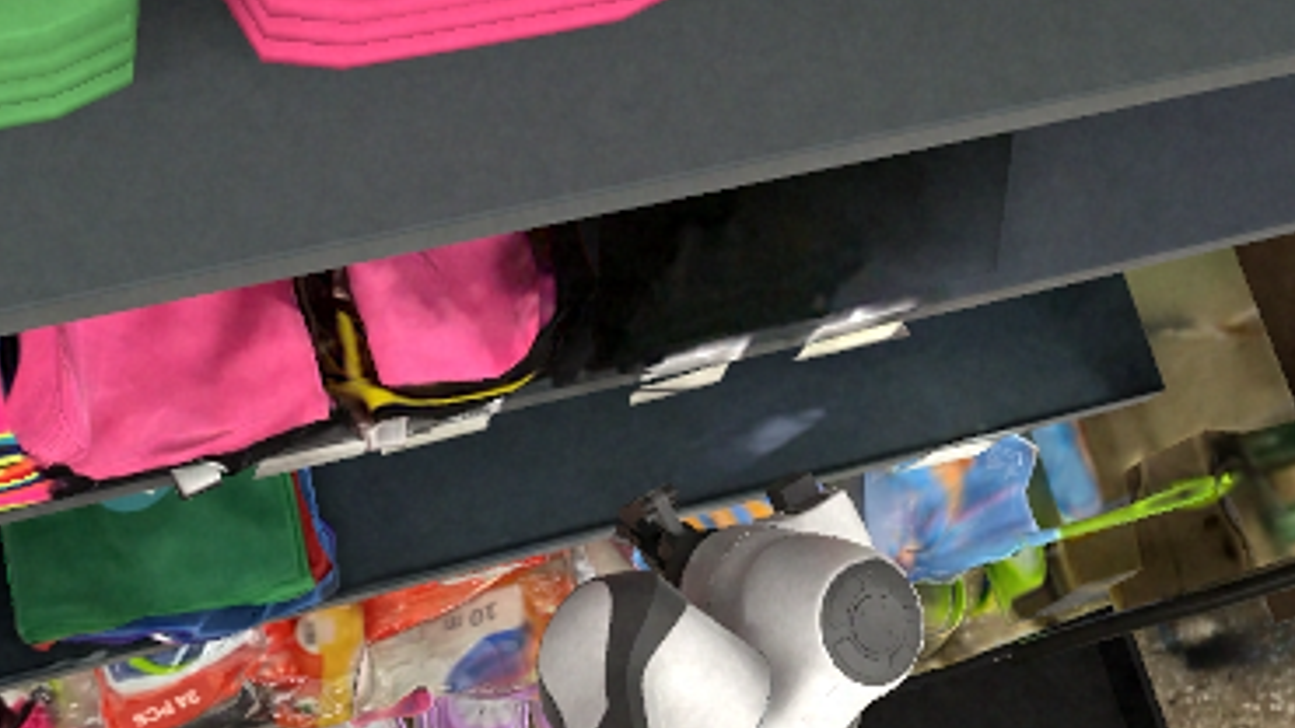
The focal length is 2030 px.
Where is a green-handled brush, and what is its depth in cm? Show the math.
Position in the image: (1139, 509)
Endpoints: (1028, 542), (1213, 485)
Apparent span = sqrt((1213 - 1028)^2 + (542 - 485)^2) = 194 px
Physical span ≈ 18.9 cm
Depth = focal length * physical span / apparent span = 2030 * 18.9 / 194 = 197.8 cm
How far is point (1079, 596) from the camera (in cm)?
220.6
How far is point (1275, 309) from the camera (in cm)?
222.5
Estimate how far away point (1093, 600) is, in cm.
232.2
